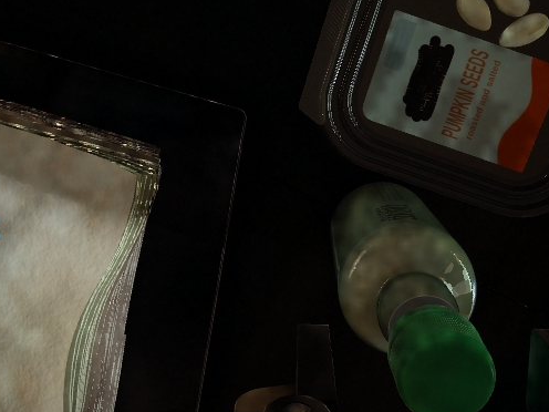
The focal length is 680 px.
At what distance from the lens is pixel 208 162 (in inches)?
11.51

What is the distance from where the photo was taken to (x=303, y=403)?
0.12 m

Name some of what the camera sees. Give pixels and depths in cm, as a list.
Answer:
- bottle (384, 219): 24.8 cm

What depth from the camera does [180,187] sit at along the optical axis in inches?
11.62

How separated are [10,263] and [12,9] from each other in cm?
13.2

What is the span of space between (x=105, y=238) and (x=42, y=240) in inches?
0.98

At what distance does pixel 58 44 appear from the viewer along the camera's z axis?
0.32 meters

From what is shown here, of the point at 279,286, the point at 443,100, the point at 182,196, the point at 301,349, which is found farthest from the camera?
the point at 279,286

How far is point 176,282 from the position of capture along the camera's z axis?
304mm

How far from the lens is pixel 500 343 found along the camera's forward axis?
0.34 m

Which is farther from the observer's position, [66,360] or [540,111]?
[540,111]

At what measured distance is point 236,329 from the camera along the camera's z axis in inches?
13.77

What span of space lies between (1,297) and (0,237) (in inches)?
0.94

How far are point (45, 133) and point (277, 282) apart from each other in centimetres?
13.5

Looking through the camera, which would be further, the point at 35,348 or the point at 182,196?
the point at 182,196

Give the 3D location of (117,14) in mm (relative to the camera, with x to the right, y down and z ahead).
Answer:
(-73, -89, 320)

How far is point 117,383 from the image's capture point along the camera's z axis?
0.32 m

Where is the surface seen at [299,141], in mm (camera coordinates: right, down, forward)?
(12, -31, 329)
